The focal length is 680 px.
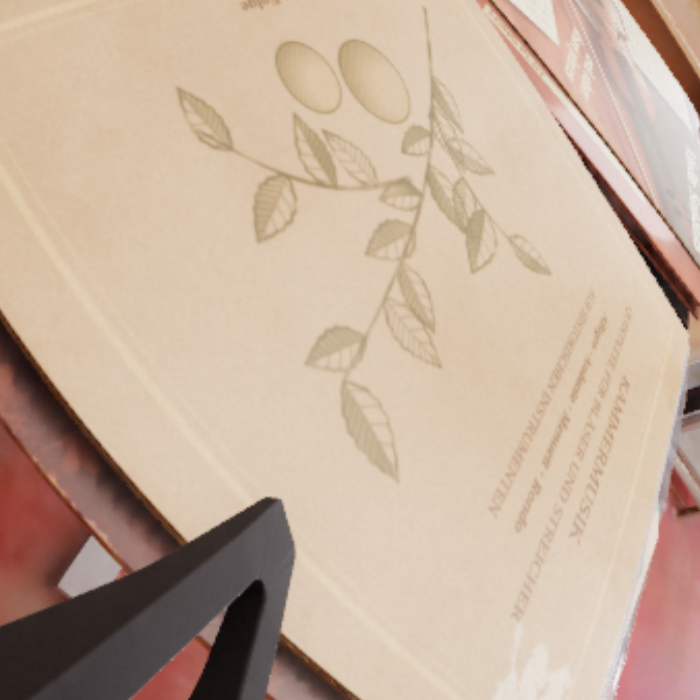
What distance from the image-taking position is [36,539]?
854 mm

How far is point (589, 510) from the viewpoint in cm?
25.9

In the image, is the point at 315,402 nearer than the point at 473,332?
Yes

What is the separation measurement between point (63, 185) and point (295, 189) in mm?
77

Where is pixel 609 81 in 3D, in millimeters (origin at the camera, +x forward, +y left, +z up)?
(478, -200, 213)

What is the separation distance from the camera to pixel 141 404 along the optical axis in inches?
6.19

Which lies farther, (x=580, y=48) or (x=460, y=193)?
(x=580, y=48)

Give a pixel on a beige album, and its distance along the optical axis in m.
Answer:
(469, 458), 0.224 m

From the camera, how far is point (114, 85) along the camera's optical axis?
17.5cm

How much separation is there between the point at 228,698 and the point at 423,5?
1.004ft

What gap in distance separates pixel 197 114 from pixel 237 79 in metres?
0.024

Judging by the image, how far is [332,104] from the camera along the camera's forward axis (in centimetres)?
23.5

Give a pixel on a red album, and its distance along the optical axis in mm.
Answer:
(574, 131), 401 mm

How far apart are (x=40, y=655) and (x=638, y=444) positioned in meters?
0.294

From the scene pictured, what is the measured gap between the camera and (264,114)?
0.692 feet

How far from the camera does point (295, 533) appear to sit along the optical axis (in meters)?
0.173

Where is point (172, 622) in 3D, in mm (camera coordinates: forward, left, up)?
(83, 24, -35)

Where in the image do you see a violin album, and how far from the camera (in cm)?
(661, 158), 50.2 cm

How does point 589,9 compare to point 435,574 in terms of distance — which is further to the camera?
point 589,9

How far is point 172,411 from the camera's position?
0.531 ft
